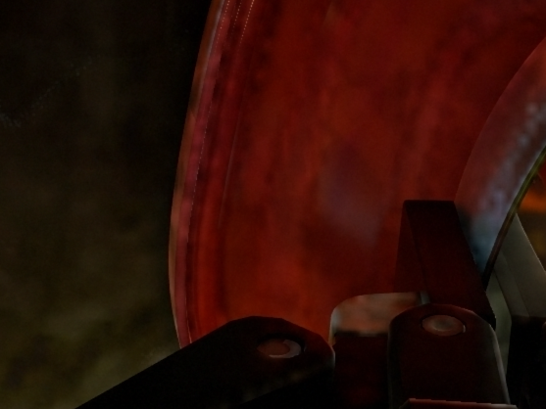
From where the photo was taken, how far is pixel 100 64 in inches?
8.37

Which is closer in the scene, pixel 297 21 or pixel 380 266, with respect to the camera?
pixel 297 21

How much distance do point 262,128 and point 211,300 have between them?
35mm

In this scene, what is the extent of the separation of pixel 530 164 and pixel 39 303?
11.9cm

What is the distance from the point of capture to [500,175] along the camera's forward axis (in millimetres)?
149

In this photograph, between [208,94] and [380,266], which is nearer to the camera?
[208,94]

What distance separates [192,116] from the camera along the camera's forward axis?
21.0 centimetres

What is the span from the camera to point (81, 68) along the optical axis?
212 millimetres

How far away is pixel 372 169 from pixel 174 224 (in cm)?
3.9

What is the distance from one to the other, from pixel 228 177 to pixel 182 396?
106 mm

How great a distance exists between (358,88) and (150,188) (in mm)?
44

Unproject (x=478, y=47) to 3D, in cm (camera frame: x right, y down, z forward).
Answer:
(3.8, -2.9, 21.3)

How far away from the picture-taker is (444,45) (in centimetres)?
21.3

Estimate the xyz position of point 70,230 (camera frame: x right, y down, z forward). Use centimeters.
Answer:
(-3.9, 0.5, 22.4)

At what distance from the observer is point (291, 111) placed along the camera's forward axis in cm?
21.5

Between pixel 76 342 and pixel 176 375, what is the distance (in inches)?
4.87

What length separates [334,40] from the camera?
0.210 m

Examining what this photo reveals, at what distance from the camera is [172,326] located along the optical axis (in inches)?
9.32

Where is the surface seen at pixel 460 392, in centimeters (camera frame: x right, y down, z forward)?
(1.8, 1.9, 11.3)

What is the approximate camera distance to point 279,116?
21.5 centimetres
